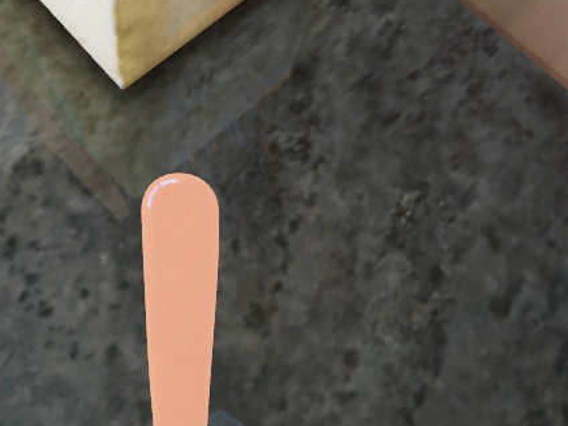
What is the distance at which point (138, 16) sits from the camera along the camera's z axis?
16.6 cm

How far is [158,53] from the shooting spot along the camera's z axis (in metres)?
0.196

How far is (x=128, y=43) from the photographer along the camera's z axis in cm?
17.4

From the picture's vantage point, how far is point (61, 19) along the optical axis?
0.195 metres
